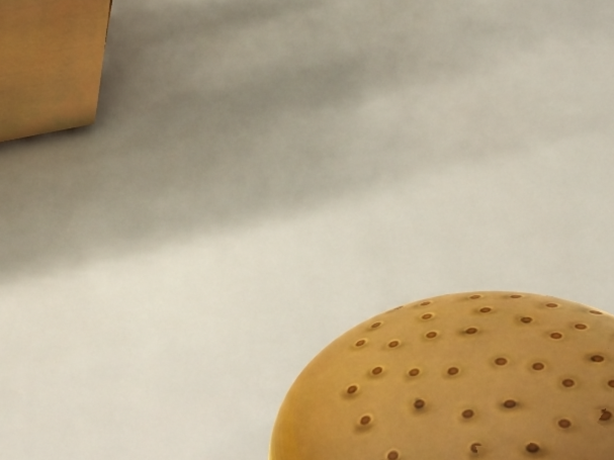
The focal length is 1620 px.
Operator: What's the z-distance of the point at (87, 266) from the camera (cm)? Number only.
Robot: 38.6
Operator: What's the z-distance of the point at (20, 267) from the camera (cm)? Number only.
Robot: 38.8
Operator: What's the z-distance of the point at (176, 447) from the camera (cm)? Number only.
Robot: 33.0
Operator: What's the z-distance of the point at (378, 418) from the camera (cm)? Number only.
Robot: 23.2
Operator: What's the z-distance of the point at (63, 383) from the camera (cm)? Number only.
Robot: 35.0
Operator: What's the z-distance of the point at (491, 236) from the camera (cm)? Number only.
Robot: 38.4
